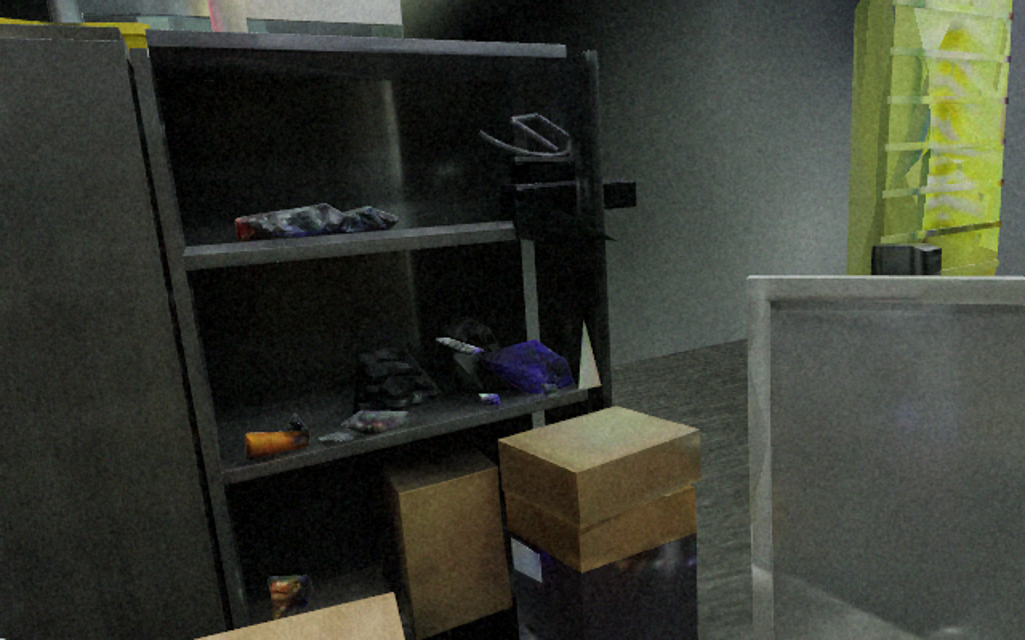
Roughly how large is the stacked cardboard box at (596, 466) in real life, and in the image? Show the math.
Real size: about 39.0 cm
Opposite edges: (508, 492), (699, 438)
Size in pixels = sqrt((699 - 508)^2 + (492 - 438)^2) = 198 px
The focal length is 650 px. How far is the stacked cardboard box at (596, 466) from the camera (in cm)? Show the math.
Depth = focal length * real size / size in pixels = 650 * 39.0 / 198 = 128.0 cm
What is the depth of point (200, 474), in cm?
114.1
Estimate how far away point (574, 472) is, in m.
1.138
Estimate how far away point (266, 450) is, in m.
1.171
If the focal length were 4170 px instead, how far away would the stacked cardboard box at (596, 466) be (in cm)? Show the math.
Depth = focal length * real size / size in pixels = 4170 * 39.0 / 198 = 821.4 cm
